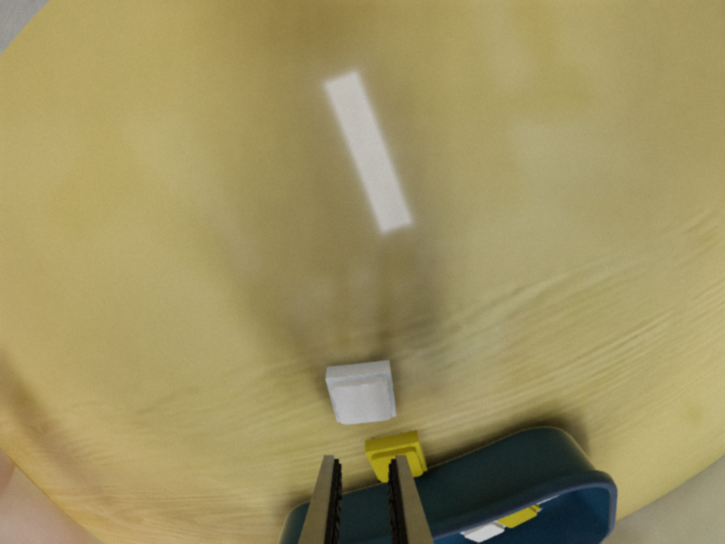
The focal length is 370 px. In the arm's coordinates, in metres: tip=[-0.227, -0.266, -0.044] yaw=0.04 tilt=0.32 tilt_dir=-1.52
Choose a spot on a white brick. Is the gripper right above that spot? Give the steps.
White brick: at (373, 386)
Where the gripper would land: (364, 417)
Error right in the picture: about 0.005 m
Error up in the picture: about 0.022 m
Picture right, in the arm's axes = (cos(yaw), sin(yaw)) = (cos(0.04), sin(0.04)) = (0.999, 0.040)
Picture up, in the arm's axes = (-sin(yaw), cos(yaw)) = (-0.040, 0.999)
Move = error right * picture right + error up * picture up = 0.005 * (0.999, 0.040) + 0.022 * (-0.040, 0.999) = (0.004, 0.022) m
Target = tip + move = (-0.227, -0.266) + (0.004, 0.022) = (-0.223, -0.244) m
Distance to move = sqrt(0.004^2 + 0.022^2) = 0.022 m
Lined up (within 0.02 m)? 0.022 >= 0.02, so no
